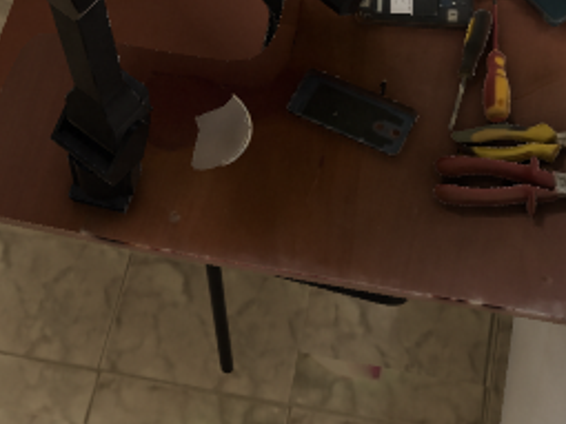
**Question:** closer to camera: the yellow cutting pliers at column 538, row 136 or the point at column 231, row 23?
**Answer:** Measured from the camera, the closer of the yellow cutting pliers at column 538, row 136 and the point at column 231, row 23 is the yellow cutting pliers at column 538, row 136.

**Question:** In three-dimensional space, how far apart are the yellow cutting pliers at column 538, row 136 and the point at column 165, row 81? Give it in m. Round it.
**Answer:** A string stretched from the yellow cutting pliers at column 538, row 136 to the point at column 165, row 81 would measure 0.4 metres.

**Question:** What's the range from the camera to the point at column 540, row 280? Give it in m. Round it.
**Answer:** The distance from the camera to the point at column 540, row 280 comes out to 1.3 metres.

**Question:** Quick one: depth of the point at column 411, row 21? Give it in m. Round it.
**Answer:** From the look of it, the point at column 411, row 21 is 1.5 metres from the camera.

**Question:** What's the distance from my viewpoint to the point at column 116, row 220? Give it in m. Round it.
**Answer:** Along the camera's viewing axis, the point at column 116, row 220 is 1.4 metres out.

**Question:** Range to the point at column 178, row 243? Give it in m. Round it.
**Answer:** The point at column 178, row 243 sits 1.3 metres from the camera.

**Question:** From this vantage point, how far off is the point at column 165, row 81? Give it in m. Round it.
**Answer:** The camera is separated from the point at column 165, row 81 by 1.4 metres.

